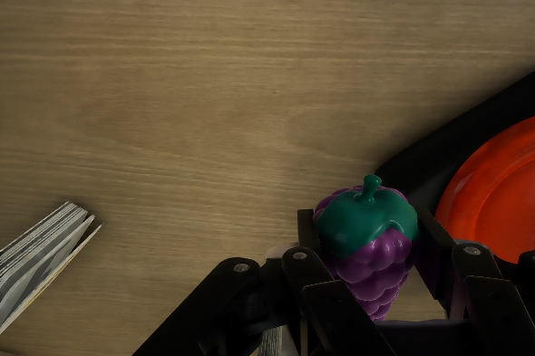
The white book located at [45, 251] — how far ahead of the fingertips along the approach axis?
Looks like 0.082m.

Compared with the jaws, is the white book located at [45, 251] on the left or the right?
I'd say left.

